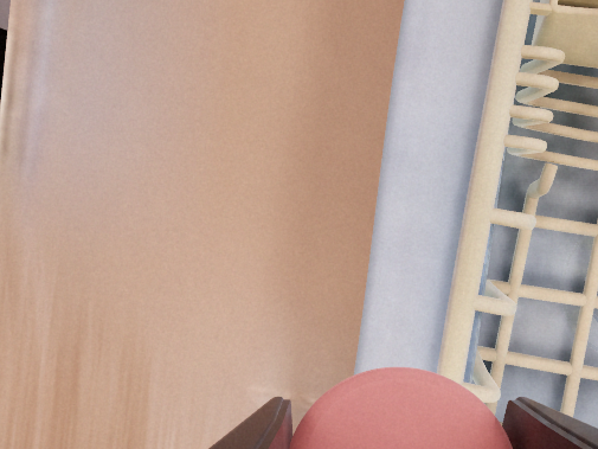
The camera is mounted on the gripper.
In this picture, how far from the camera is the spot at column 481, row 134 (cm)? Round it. 21cm, roughly.
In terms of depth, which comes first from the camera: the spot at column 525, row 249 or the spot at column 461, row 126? The nearer one is the spot at column 461, row 126.
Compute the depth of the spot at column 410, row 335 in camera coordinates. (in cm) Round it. 22cm or so.
